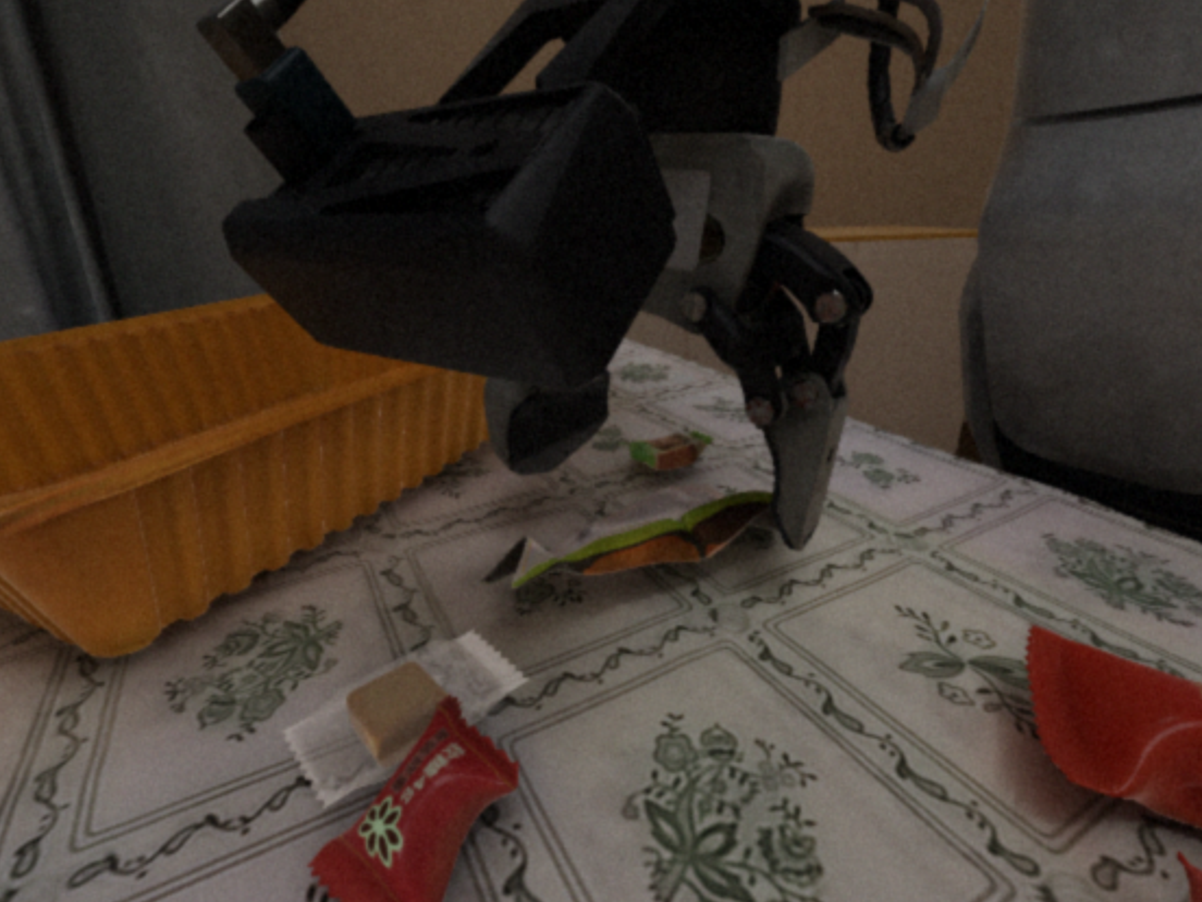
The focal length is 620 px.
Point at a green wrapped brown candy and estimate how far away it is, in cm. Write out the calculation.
Location: (669, 445)
Edges: (631, 458), (707, 445)
Span in the image = sqrt((707 - 631)^2 + (458 - 445)^2) = 77 px
Real span ≈ 3.8 cm
Depth = focal length * real span / span in the image = 620 * 3.8 / 77 = 30.6 cm
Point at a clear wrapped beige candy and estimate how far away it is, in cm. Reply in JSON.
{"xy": [369, 728], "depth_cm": 13.7}
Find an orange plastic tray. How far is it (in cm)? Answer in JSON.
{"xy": [175, 430], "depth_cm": 34.0}
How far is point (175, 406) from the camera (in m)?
0.341
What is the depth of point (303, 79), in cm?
9.4
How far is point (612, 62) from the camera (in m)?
0.100
